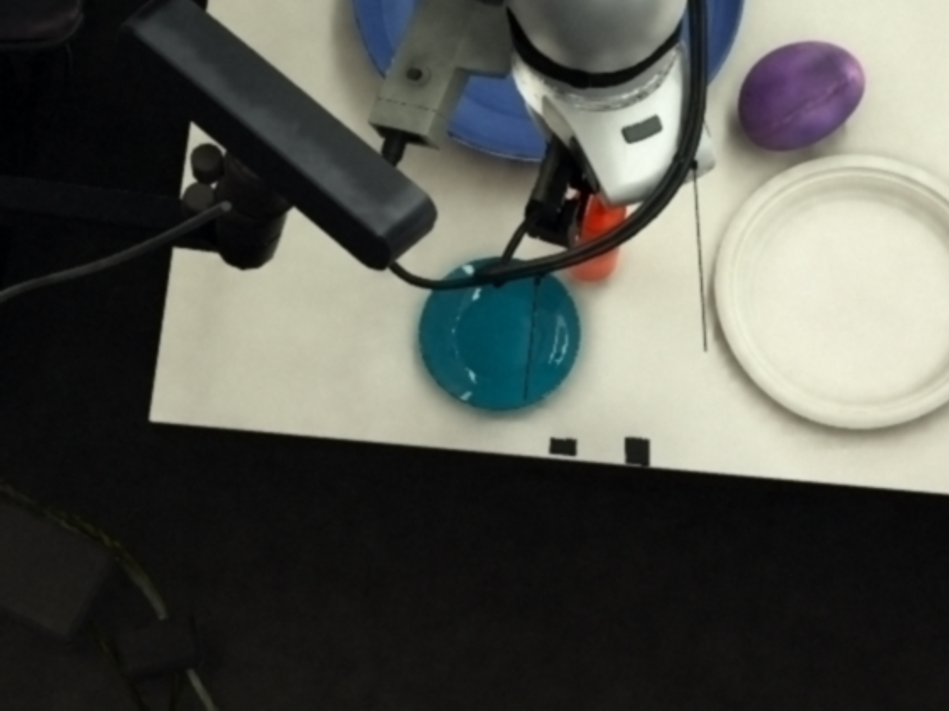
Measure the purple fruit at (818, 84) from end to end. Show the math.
True size ≈ 8.4 cm
Edge pixels: (741, 123), (861, 63)
Size in the image = √((861 − 741)² + (123 − 63)²) = 134 px
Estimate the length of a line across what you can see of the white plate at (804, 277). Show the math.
True size ≈ 17.7 cm
Edge pixels: (860, 155), (860, 428)
Size in the image = 428 − 155 = 273 px
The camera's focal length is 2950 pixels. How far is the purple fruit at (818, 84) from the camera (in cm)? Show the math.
Depth = focal length × true size ÷ size in the image = 2950 × 8.4 ÷ 134 = 184.9 cm
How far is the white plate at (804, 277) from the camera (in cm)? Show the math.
Depth = focal length × true size ÷ size in the image = 2950 × 17.7 ÷ 273 = 191.3 cm
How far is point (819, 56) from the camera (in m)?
1.82
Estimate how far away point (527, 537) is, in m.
2.56
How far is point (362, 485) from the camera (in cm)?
257.9
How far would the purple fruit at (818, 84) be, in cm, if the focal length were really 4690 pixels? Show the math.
Depth = focal length × true size ÷ size in the image = 4690 × 8.4 ÷ 134 = 294.0 cm
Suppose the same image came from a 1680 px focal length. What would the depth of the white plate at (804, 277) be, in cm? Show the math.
Depth = focal length × true size ÷ size in the image = 1680 × 17.7 ÷ 273 = 108.9 cm
